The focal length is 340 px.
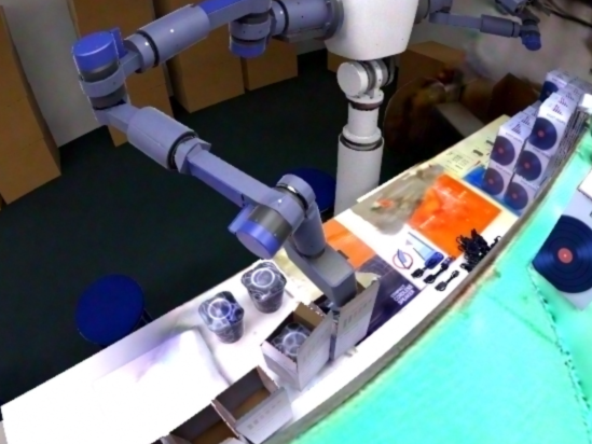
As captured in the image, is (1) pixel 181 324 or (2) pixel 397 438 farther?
(1) pixel 181 324

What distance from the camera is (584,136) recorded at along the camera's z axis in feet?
1.828

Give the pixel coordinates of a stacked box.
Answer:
(501, 179)

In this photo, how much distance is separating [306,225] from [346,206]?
88.5 centimetres

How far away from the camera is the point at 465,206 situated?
3.244 feet

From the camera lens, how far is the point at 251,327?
2.469 feet

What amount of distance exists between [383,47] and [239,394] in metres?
0.924

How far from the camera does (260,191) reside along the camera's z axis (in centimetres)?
40.8

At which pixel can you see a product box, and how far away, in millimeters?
(358, 305), 564 millimeters

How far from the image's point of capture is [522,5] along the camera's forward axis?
712 mm

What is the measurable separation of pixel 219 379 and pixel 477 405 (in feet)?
1.802

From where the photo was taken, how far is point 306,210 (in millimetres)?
435

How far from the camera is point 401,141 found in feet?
7.652

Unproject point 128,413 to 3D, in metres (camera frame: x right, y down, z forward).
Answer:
(-0.358, 0.410, 0.594)

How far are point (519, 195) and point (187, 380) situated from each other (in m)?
1.073

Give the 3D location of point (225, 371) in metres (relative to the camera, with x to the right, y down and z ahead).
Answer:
(-0.151, 0.320, 0.678)

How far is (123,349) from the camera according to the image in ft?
2.324

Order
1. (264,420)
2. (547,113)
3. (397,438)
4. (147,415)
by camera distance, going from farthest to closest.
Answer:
(547,113) > (147,415) > (264,420) > (397,438)

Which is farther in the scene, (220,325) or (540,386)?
(220,325)
